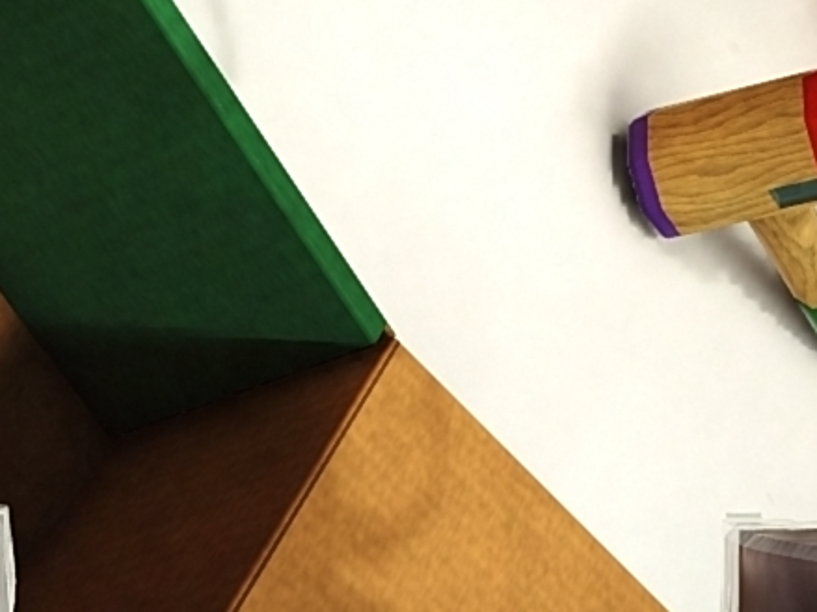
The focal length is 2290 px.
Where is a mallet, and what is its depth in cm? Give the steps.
Pixel: (674, 155)
Edges: (729, 89), (761, 217)
Apparent size = √((761 - 729)² + (217 - 89)²) = 132 px
Real size ≈ 4.4 cm
Depth = focal length × real size / apparent size = 2290 × 4.4 / 132 = 76.3 cm
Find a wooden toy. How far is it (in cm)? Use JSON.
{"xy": [797, 261], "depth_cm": 79.8}
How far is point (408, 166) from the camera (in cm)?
66.6
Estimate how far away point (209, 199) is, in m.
0.476
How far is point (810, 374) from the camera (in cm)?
84.2
